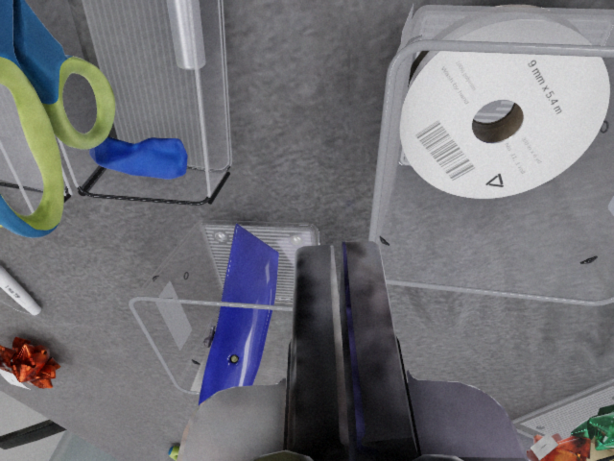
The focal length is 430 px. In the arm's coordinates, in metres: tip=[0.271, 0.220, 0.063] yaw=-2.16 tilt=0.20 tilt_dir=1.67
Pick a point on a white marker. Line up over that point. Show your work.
White marker: at (5, 276)
Where the gripper would land: (370, 31)
Gap right in the image ≈ -0.281 m
Gap up in the image ≈ -0.204 m
Image right, in the arm's axes = (cos(yaw), sin(yaw)) = (cos(-2.16), sin(-2.16)) = (-0.556, -0.831)
Image up, in the arm's axes = (-sin(yaw), cos(yaw)) = (0.831, -0.556)
Move = gap right * image right + gap up * image up = -0.281 * (-0.556, -0.831) + (-0.204) * (0.831, -0.556) = (-0.013, 0.347) m
Goal = tip + move = (0.271, 0.220) + (-0.013, 0.347) = (0.258, 0.567) m
Length of the move = sqrt((-0.013)^2 + 0.347^2) = 0.347 m
Lined up before the move (within 0.02 m)? 0.347 >= 0.02, so no
